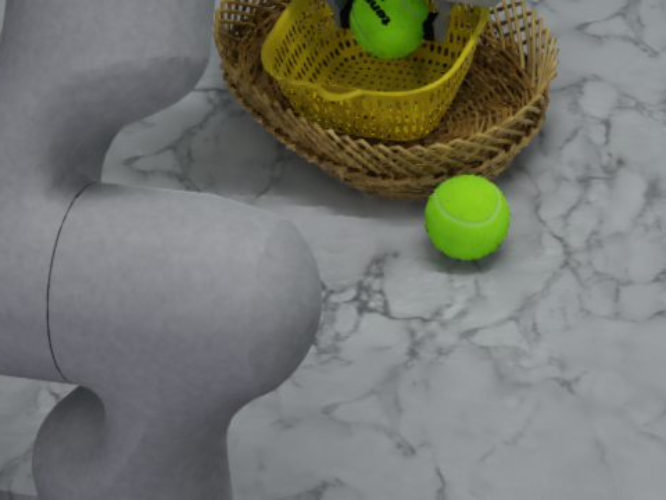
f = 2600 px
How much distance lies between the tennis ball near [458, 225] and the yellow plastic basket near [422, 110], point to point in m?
~0.13 m
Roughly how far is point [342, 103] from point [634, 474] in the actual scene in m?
~0.46 m
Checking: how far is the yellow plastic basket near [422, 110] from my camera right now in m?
~1.97 m
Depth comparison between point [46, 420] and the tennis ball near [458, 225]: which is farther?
the tennis ball near [458, 225]
